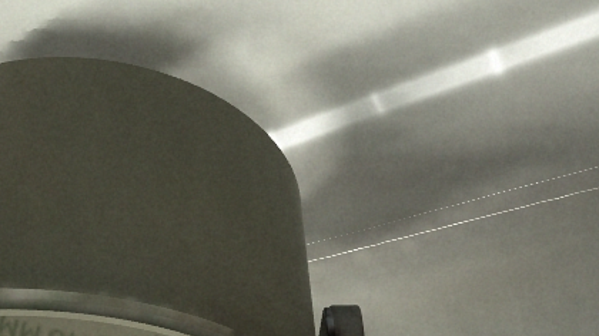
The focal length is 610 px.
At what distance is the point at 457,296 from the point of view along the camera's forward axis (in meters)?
0.17

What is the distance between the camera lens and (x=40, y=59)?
10.3 centimetres

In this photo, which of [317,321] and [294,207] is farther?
[317,321]

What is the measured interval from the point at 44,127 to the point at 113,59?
4.5 centimetres

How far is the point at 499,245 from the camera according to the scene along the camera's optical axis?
173mm

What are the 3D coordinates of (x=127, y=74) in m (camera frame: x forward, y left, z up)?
(0.104, 0.030, 0.016)

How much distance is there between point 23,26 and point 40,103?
40 millimetres

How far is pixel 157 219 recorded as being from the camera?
8.6 cm

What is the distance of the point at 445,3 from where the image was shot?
0.13m

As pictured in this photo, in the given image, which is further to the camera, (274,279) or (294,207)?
(294,207)

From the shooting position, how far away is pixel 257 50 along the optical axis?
133mm

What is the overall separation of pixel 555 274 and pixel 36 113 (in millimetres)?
132

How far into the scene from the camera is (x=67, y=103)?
0.10 metres

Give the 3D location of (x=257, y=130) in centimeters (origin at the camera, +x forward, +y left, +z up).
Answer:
(11.7, 0.8, 0.7)

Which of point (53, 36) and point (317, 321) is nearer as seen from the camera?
point (53, 36)

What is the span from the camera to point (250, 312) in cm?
8.8

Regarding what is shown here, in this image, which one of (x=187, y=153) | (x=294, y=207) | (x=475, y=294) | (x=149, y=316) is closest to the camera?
(x=149, y=316)

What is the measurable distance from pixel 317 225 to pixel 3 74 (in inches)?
4.03

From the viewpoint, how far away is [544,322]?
0.16 metres

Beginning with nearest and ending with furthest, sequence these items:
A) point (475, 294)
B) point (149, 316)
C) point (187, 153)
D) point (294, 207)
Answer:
1. point (149, 316)
2. point (187, 153)
3. point (294, 207)
4. point (475, 294)

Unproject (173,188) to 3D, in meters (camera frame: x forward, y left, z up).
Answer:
(0.091, 0.019, -0.003)

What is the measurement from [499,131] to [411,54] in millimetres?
35

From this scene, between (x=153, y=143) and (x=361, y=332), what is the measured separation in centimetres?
4.9
